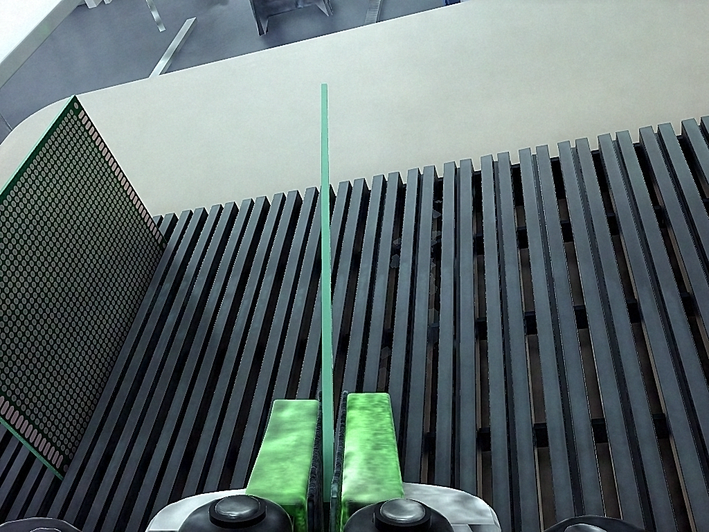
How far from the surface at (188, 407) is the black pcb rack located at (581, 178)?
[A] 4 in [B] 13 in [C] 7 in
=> C
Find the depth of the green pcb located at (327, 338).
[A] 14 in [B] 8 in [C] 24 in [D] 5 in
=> D
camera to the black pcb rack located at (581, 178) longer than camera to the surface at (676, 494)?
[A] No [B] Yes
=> B
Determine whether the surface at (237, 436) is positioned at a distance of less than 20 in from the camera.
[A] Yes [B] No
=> A
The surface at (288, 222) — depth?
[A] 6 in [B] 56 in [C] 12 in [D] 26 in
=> C
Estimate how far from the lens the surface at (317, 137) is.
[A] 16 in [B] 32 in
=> A
